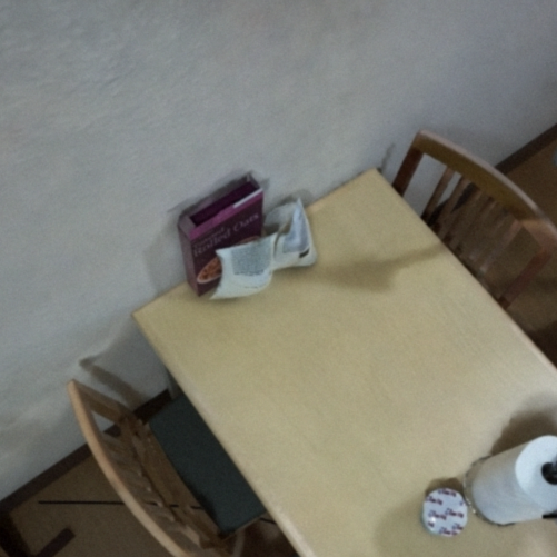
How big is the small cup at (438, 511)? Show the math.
Actual size ≈ 10.0 cm
Edge pixels: (420, 511), (468, 511)
Size in the image = 468 − 420 = 48 px
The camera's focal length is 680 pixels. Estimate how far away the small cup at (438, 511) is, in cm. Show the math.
Distance from the camera = focal length × actual size / size in the image = 680 × 10.0 / 48 = 141.7 cm
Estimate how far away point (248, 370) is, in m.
1.58
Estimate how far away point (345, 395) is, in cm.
157.5
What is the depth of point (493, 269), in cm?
261.9
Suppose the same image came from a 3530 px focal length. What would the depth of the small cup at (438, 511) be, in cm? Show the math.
Distance from the camera = focal length × actual size / size in the image = 3530 × 10.0 / 48 = 735.4 cm
